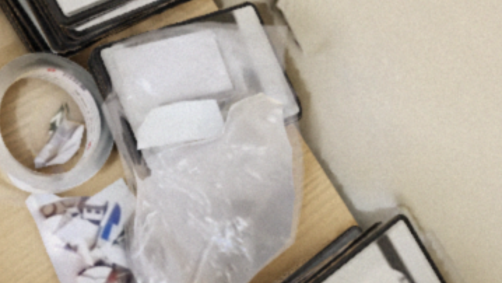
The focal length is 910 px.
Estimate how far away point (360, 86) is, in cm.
74.8
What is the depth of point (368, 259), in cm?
69.4
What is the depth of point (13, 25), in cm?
68.8
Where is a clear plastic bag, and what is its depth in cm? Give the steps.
Position in the image: (224, 132)
Edges: (125, 180), (306, 153)
Size in pixels = √((306 − 125)² + (180 − 153)²) = 183 px
Real size ≈ 13.2 cm
Distance from the camera = focal length × real size / size in pixels = 910 × 13.2 / 183 = 65.6 cm
